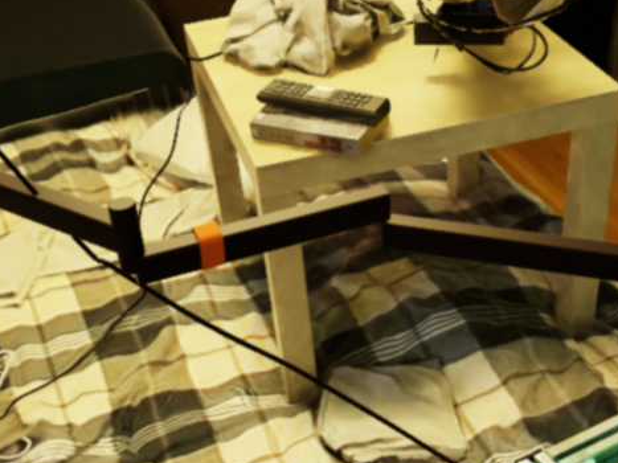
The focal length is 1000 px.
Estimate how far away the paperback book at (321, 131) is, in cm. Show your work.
Physical size ≈ 17.9 cm
Endpoints: (250, 125), (378, 136)
Size in pixels = √((378 − 250)² + (136 − 125)²) = 128 px
Depth = focal length × physical size ÷ size in pixels = 1000 × 17.9 ÷ 128 = 139.8 cm
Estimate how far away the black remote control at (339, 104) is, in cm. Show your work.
Physical size ≈ 18.4 cm
Endpoints: (260, 91), (388, 113)
Size in pixels = √((388 − 260)² + (113 − 91)²) = 130 px
Depth = focal length × physical size ÷ size in pixels = 1000 × 18.4 ÷ 130 = 141.5 cm
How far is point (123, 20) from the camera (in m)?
3.140
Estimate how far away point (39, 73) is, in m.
2.833
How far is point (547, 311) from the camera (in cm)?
173.1
